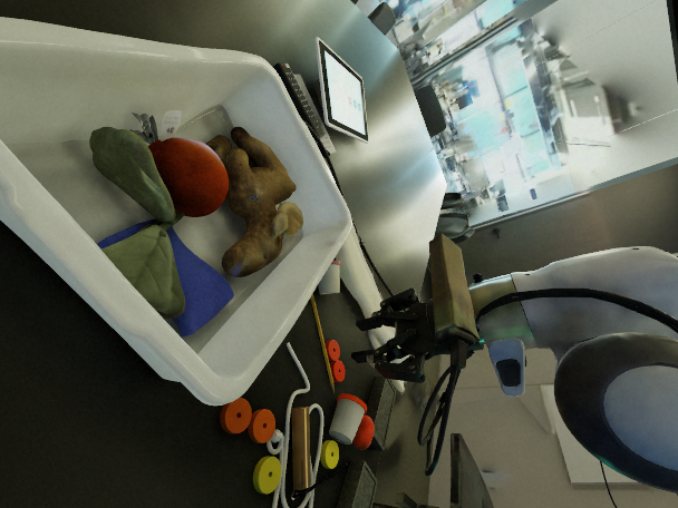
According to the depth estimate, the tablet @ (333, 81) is 29.0 in from the camera.
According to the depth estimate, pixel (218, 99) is 15.8 in from the camera.
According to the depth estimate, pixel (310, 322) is 18.2 in from the camera.
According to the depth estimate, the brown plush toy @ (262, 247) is 13.5 in from the camera.
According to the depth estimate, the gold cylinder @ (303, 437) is 13.5 in from the camera.
